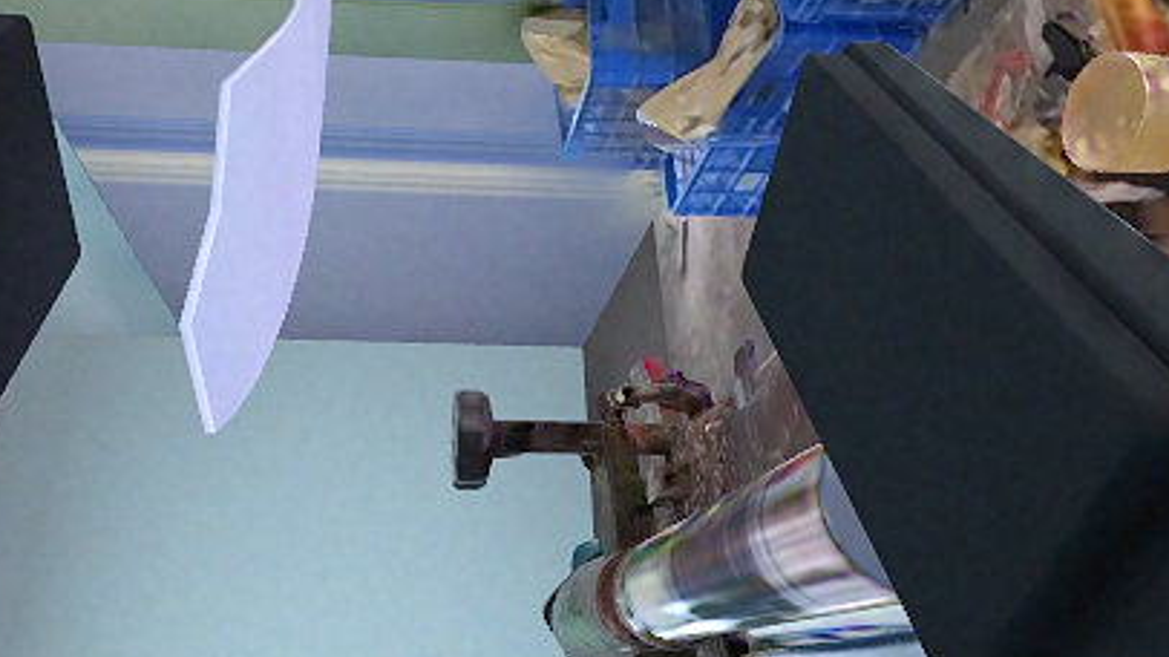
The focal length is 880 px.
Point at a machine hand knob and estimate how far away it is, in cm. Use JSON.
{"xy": [479, 427], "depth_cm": 37.2}
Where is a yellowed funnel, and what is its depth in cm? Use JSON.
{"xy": [1130, 128], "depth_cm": 72.5}
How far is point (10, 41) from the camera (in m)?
0.064
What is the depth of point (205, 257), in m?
0.061
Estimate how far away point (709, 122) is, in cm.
194.9
